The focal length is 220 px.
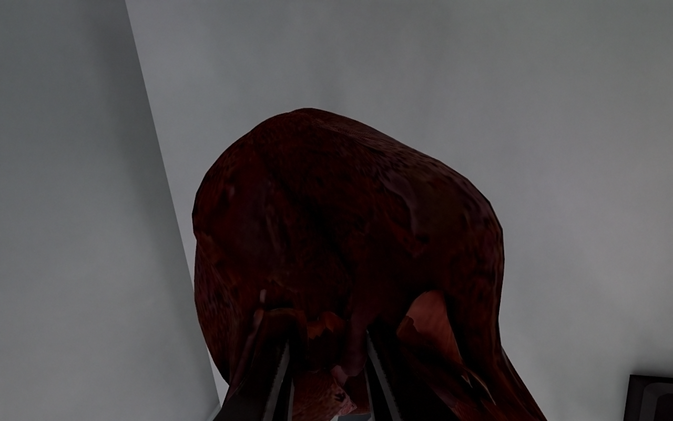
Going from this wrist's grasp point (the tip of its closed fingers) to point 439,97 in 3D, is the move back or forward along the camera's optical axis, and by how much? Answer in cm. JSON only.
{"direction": "forward", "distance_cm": 11.7}

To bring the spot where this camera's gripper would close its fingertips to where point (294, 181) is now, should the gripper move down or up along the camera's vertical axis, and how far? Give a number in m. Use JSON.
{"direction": "up", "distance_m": 0.059}

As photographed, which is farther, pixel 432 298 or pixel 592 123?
pixel 592 123

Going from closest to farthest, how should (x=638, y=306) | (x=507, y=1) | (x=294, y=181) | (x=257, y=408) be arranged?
(x=257, y=408)
(x=294, y=181)
(x=507, y=1)
(x=638, y=306)

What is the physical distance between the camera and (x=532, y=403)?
66mm

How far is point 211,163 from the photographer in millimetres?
277

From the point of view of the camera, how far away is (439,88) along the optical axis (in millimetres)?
209

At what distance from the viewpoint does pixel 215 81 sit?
255 mm

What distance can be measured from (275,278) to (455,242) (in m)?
0.064

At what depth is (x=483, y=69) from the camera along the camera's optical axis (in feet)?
0.654

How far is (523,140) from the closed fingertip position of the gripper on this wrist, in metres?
0.232

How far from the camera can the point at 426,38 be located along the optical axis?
204 millimetres

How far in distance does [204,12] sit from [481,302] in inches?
13.82

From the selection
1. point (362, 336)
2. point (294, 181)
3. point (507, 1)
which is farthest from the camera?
point (507, 1)

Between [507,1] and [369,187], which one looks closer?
[369,187]

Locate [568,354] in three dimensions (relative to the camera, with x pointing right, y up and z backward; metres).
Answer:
(0.238, -0.148, -0.231)

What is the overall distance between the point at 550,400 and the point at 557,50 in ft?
1.141

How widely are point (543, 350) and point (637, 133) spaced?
21.9 centimetres

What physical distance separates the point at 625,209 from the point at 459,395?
10.39 inches

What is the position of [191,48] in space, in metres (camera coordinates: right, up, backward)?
(-0.164, 0.183, -0.254)

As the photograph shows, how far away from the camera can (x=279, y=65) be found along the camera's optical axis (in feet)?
0.776

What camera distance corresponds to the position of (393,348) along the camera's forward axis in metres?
0.069

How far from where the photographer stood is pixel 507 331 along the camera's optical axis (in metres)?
0.239

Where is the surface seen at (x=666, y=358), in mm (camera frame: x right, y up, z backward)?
(313, -140, -213)

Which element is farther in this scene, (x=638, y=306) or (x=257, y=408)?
(x=638, y=306)

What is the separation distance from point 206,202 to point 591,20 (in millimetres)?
308

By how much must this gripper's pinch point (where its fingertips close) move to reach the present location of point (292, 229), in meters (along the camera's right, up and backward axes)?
(-0.016, 0.038, -0.005)
